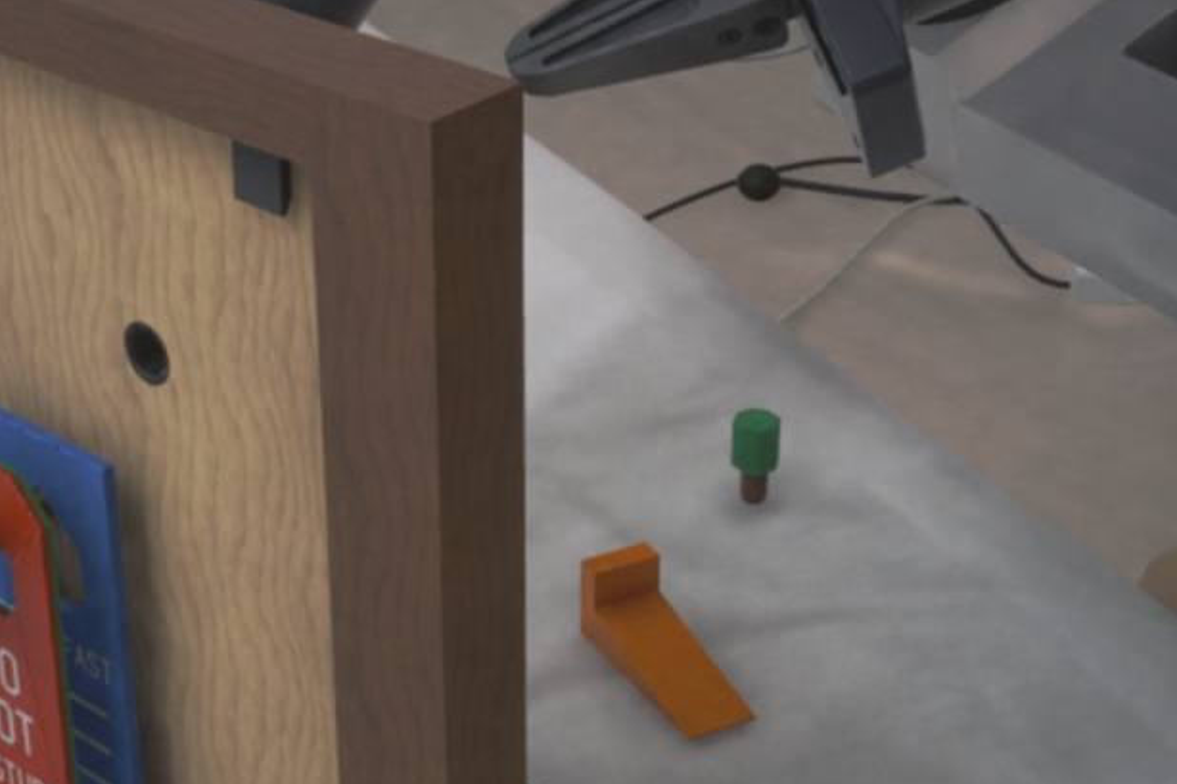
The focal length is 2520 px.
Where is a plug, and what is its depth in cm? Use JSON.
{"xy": [750, 451], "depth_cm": 93.8}
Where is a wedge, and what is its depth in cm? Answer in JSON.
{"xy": [625, 593], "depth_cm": 86.8}
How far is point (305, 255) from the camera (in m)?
0.56
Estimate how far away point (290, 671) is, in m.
0.62
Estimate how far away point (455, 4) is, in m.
2.65
